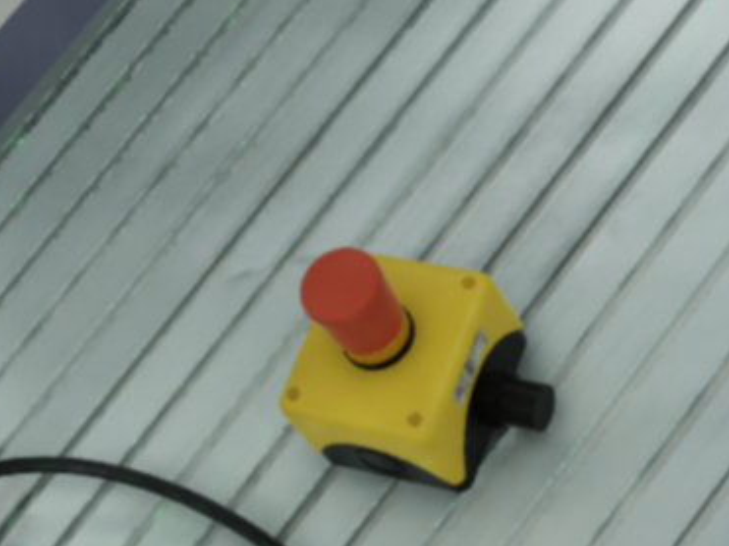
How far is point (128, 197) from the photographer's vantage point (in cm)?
107.5

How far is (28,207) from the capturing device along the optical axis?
3.596 ft

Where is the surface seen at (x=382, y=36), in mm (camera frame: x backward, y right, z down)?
(-1066, 8, -112)

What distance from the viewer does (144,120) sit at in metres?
1.098

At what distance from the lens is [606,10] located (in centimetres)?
102.4

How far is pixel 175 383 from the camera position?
1.010 m

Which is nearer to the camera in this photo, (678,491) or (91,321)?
(678,491)

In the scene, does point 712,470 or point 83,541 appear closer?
point 712,470

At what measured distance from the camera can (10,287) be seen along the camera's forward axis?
42.49 inches

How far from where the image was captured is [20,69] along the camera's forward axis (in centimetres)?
224.3

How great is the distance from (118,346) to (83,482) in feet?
0.223

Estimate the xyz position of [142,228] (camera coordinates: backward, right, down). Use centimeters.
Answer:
(-106.2, -10.5, -2.1)

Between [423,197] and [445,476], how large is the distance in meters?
0.154

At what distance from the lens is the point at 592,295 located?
37.46 inches

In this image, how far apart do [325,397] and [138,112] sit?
0.251 metres

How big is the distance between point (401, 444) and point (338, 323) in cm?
6.1

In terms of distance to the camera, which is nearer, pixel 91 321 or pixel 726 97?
pixel 726 97
